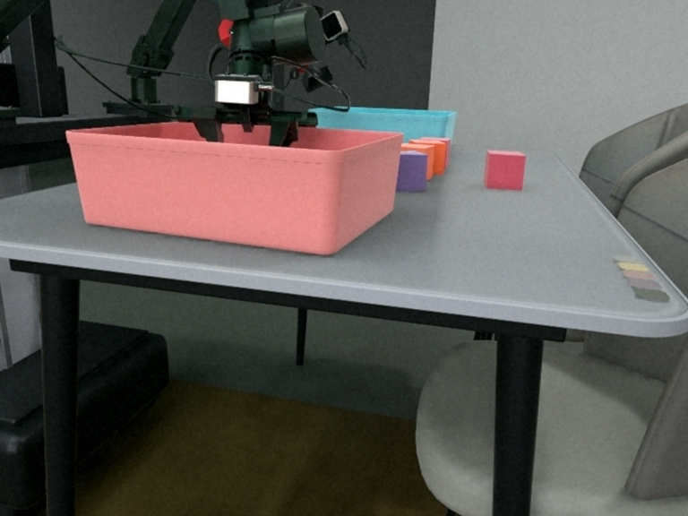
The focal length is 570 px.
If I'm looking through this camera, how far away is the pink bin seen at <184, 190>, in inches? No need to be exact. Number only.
23
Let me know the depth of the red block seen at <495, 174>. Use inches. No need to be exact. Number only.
38
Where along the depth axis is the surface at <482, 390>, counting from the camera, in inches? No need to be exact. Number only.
34
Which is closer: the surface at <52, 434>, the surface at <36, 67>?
surface at <52, 434>
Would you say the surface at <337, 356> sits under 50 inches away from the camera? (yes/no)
no
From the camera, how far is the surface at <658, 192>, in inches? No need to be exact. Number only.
36
